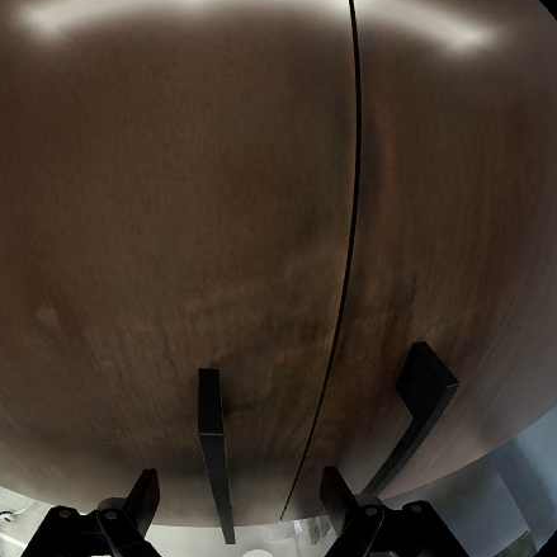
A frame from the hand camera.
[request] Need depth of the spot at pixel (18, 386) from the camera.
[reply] 10.5 cm.
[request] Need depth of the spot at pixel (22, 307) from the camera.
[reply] 8.7 cm.
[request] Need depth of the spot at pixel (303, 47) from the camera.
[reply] 7.1 cm.
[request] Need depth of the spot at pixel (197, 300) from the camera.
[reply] 10.2 cm.
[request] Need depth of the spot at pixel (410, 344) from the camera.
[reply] 13.4 cm.
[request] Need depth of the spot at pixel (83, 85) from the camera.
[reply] 6.1 cm.
